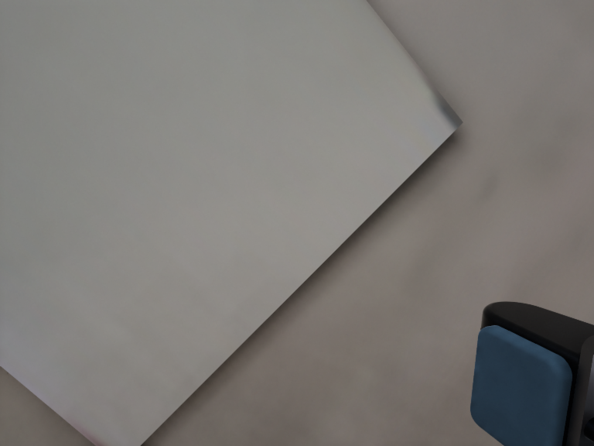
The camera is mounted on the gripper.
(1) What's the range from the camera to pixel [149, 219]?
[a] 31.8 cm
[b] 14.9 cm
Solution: b
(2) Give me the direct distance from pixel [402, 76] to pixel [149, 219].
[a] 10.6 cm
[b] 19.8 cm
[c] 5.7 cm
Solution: a
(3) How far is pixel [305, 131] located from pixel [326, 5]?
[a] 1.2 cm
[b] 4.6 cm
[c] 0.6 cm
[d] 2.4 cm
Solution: b
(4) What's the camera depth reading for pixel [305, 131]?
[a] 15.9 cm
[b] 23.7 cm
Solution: a
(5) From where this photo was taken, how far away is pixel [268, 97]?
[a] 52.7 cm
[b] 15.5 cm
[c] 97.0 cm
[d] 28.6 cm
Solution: b
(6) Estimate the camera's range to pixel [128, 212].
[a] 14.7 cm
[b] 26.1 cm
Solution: a
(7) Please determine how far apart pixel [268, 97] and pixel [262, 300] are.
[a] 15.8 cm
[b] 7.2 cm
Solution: b
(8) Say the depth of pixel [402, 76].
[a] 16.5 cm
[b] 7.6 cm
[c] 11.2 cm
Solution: a
